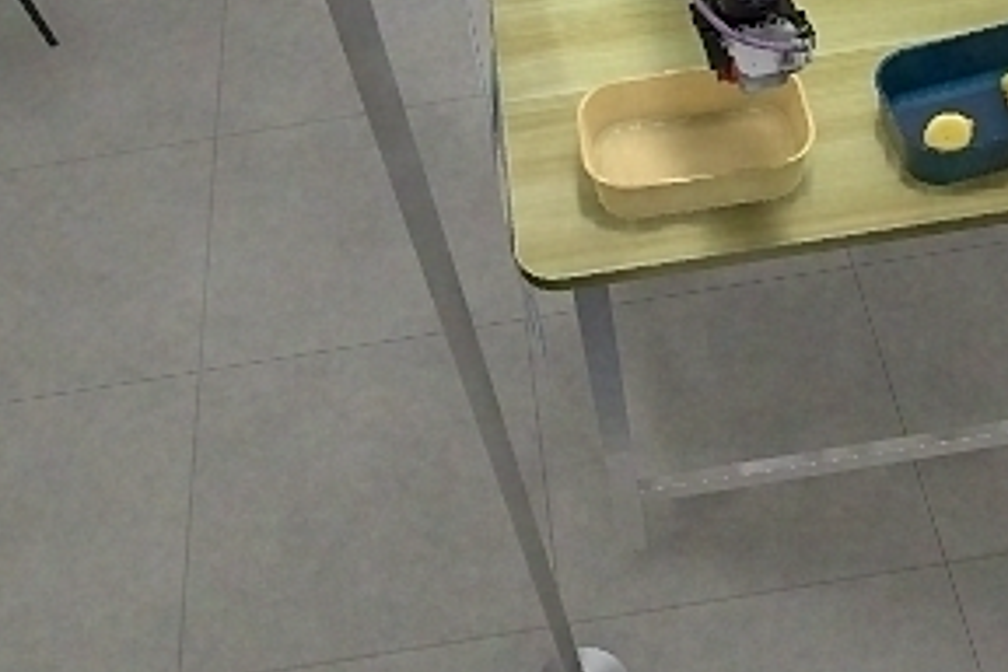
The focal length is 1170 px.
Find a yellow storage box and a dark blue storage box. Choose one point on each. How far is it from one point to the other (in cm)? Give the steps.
Yellow storage box: at (642, 152), depth ~ 128.6 cm
Dark blue storage box: at (957, 64), depth ~ 128.2 cm
Offset in the image plane ~ 35.9 cm
Depth offset = 128.6 - 128.2 = 0.4 cm
Straight-line distance = sqrt(offset in the image plane**2 + depth offset**2) = sqrt(35.9**2 + 0.4**2) = 35.9 cm
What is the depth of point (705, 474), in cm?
171.0
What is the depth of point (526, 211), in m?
1.256
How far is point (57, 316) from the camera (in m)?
2.210
